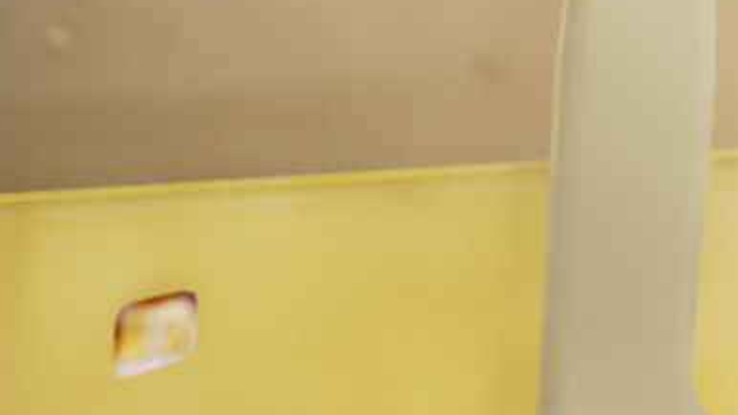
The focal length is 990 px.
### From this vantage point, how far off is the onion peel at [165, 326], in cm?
The camera is 20.1 cm from the onion peel at [165, 326].

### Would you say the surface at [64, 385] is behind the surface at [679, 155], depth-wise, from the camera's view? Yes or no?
Yes.

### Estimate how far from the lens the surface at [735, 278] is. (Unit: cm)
It's 19.3 cm away.

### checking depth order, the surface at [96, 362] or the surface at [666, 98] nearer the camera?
That's the surface at [666, 98].

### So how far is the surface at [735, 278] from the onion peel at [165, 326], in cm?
roughly 11.3 cm

